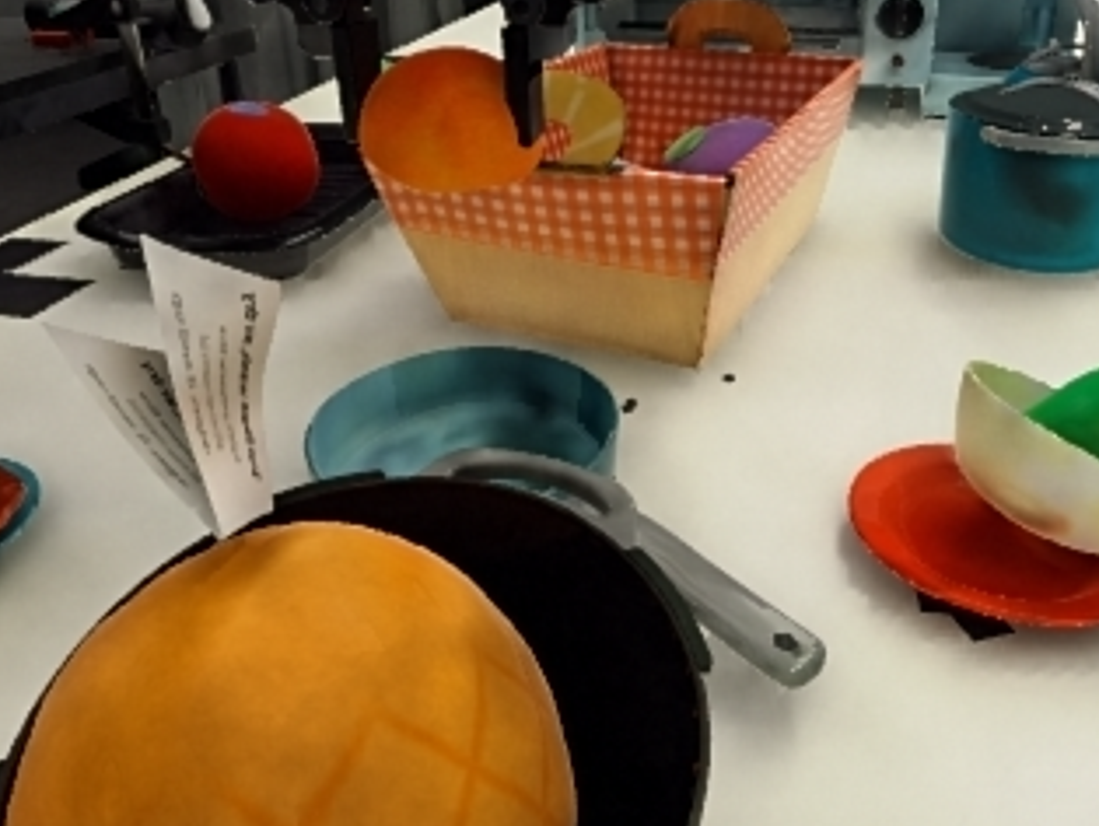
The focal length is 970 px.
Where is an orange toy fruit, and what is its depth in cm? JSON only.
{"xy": [435, 145], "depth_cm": 28.8}
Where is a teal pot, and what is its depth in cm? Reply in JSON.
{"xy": [999, 187], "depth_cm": 52.7}
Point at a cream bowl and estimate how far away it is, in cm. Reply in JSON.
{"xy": [1083, 505], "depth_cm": 28.5}
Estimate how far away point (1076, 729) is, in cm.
26.2
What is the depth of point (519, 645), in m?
0.173
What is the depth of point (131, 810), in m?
0.126
